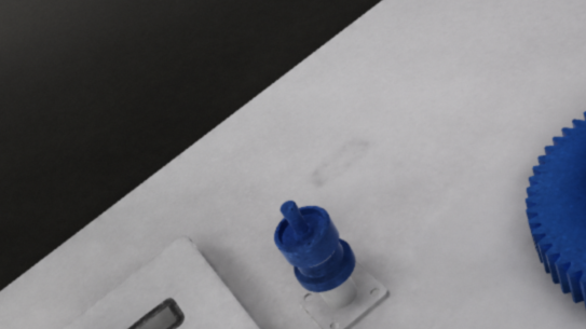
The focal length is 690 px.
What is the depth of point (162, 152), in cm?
26.3
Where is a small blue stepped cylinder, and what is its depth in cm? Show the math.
Location: (296, 234)
Endpoints: (287, 261), (336, 227)
Size in pixels = sqrt((336 - 287)^2 + (261 - 227)^2) = 60 px
Actual size: about 1.3 cm
Distance from the camera = focal length * actual size / size in pixels = 690 * 1.3 / 60 = 14.9 cm
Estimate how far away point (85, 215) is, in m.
0.257
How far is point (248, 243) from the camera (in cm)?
19.7
